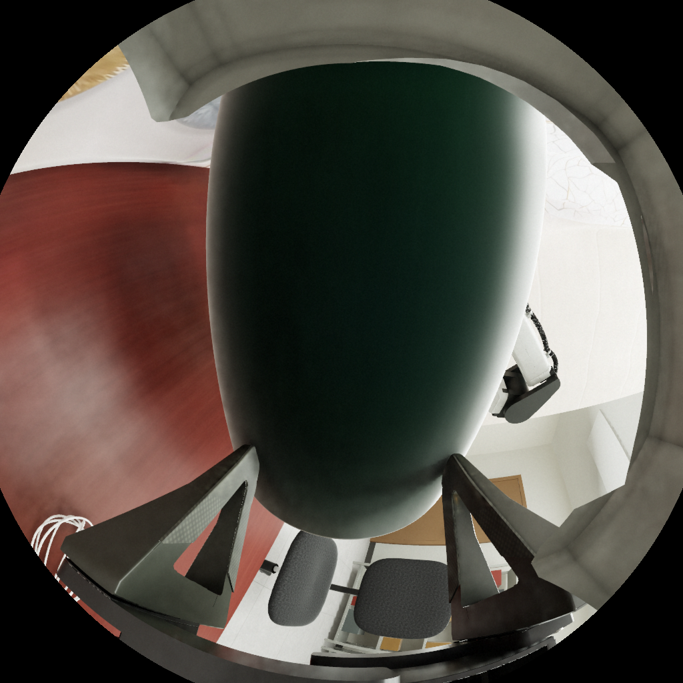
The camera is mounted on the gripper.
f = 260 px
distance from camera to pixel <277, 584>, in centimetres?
~56.2 cm
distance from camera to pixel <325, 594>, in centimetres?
~74.1 cm
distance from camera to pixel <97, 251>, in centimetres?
~13.6 cm
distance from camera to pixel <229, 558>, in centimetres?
~6.2 cm
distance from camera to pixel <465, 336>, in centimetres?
~6.0 cm
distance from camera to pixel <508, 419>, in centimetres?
~38.8 cm
